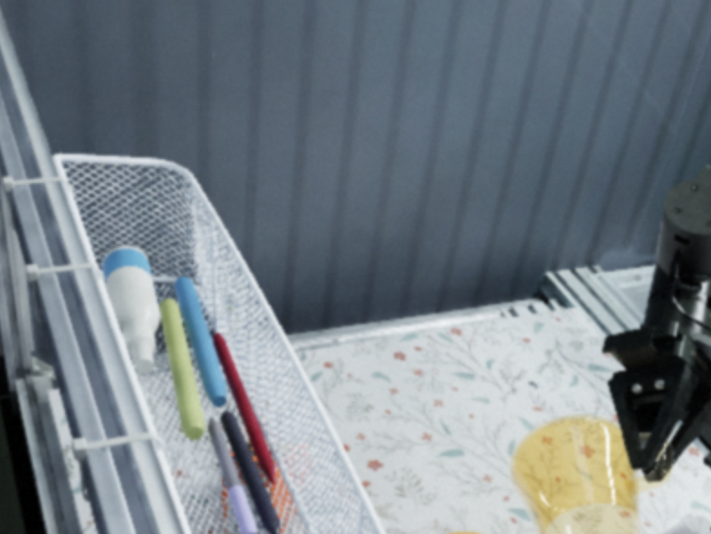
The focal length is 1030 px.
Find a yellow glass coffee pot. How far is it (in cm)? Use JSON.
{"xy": [579, 471], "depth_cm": 77.6}
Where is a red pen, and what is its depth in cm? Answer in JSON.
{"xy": [252, 429], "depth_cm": 61.8}
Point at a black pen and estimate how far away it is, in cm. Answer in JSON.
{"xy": [255, 487], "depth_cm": 57.6}
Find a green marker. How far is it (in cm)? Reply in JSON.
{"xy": [187, 406], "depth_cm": 61.2}
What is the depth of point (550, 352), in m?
1.318
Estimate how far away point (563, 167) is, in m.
1.343
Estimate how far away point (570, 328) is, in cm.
136.0
